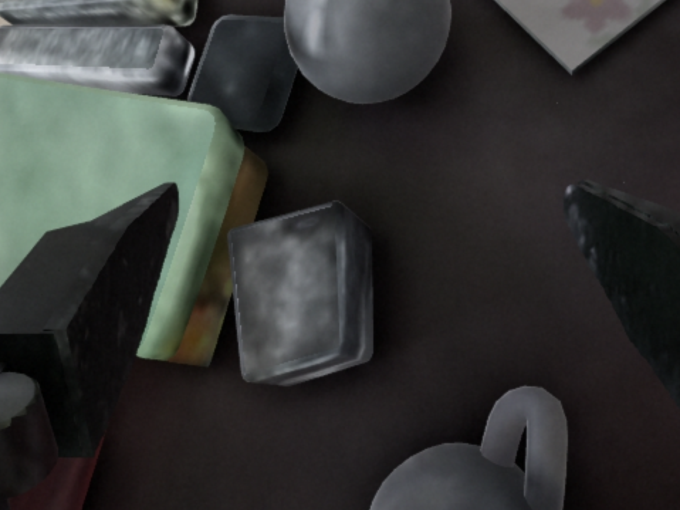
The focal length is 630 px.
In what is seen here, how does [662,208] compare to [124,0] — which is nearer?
[662,208]

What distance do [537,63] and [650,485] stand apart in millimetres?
134

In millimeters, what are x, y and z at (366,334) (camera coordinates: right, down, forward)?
(9, 26, 207)

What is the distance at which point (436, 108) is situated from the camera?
0.741ft

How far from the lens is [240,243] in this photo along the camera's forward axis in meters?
0.20

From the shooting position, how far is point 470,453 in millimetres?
178

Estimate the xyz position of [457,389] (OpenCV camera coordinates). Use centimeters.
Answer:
(3.7, 4.2, 20.2)

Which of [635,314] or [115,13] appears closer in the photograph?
[635,314]

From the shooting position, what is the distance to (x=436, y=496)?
16.7 cm

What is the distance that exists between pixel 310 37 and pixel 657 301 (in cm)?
13.5

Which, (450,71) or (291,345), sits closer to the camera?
(291,345)

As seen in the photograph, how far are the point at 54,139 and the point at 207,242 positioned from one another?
0.250 ft

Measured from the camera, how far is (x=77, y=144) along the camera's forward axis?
0.740 ft

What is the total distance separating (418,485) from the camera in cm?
17.0

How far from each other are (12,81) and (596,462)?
249 mm

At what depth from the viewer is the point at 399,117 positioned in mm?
230

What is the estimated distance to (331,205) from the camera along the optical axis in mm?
194
